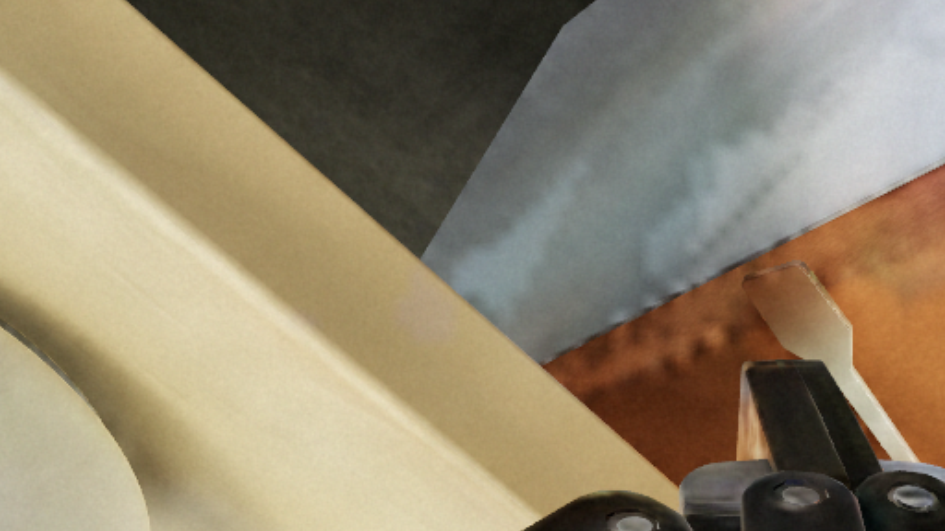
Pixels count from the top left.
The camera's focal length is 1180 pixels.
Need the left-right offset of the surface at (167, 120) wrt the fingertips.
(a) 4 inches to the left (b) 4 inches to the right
a
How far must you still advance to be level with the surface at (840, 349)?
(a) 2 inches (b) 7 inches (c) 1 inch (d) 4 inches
b
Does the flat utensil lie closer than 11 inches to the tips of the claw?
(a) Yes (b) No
a
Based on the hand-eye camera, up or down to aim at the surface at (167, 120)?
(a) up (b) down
a
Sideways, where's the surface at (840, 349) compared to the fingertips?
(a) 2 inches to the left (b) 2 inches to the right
b
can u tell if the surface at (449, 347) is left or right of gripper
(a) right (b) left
b
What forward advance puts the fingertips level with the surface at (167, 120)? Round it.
1 inch.
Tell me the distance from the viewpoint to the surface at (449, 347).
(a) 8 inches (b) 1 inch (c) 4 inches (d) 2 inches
a
